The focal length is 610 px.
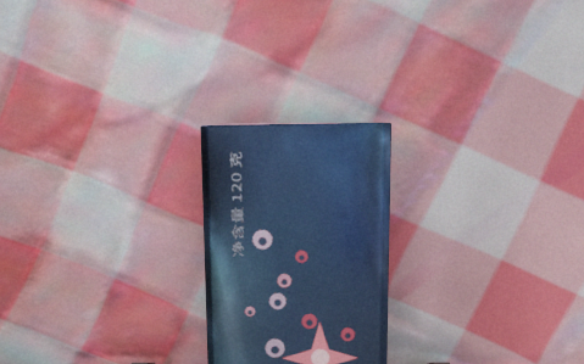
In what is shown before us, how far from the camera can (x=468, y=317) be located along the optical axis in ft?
0.699

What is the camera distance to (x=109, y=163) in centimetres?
21.1

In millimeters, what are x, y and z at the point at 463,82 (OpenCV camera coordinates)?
(58, -34, 205)

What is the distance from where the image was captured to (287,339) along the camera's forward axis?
0.177 metres

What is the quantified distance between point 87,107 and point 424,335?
5.52 inches

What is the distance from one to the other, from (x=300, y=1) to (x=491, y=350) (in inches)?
5.40

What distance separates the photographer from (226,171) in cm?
17.2

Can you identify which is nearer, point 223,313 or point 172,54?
point 223,313

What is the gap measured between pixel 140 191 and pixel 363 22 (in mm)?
95

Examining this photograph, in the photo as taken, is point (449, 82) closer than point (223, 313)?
No

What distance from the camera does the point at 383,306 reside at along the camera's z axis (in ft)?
0.575

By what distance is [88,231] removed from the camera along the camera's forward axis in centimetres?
21.4

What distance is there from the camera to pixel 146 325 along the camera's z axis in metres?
0.218

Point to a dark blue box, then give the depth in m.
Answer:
(305, 283), 0.175 m

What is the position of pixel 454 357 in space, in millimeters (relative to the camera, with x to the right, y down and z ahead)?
(57, 62, 215)

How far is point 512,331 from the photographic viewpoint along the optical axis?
0.700 ft

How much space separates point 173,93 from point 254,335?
84 millimetres
